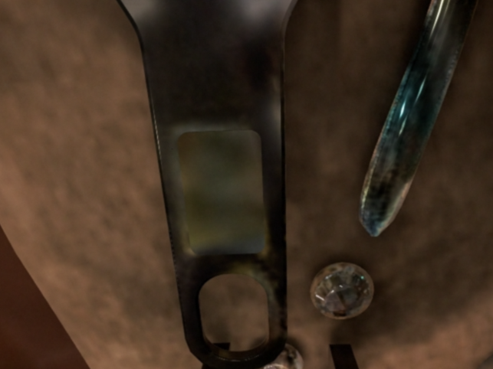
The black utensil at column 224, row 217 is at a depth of 80 mm.
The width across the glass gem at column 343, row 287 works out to 18 mm.
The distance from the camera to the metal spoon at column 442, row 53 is 94 mm.
